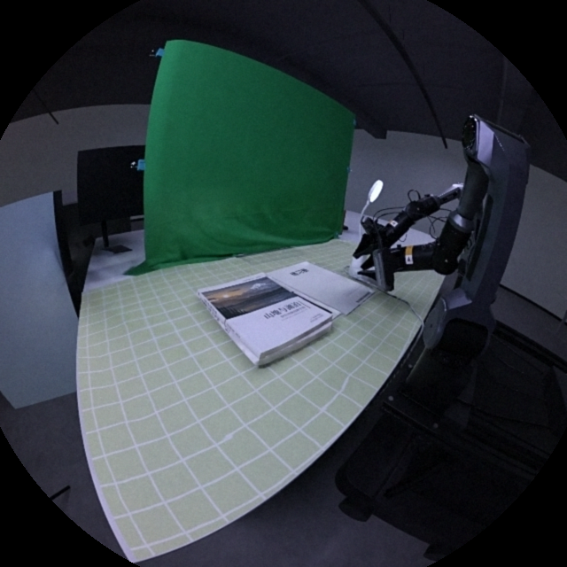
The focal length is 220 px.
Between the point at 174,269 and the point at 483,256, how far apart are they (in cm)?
71.7

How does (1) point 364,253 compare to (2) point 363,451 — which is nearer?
(1) point 364,253

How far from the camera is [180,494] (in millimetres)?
136

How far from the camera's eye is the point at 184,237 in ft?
2.090

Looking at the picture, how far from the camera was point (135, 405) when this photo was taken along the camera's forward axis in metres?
0.224

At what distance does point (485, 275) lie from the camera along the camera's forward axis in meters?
0.182

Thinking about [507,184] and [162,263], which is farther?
[162,263]

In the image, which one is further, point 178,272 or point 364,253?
point 178,272

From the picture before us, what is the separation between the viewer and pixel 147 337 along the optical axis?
0.352m

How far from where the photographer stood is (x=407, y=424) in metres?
0.271

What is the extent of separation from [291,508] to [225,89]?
1.523 meters

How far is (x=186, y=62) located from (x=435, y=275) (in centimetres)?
133.8

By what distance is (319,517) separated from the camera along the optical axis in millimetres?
495

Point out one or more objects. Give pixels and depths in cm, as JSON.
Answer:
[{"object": "book", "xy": [245, 302], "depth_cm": 44.8}]

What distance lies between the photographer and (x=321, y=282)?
2.169 feet

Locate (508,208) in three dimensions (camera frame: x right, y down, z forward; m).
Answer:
(0.253, -0.084, 0.141)

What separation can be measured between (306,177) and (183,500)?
104.9 centimetres

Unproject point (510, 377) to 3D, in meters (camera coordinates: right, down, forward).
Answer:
(0.634, 0.263, 0.329)
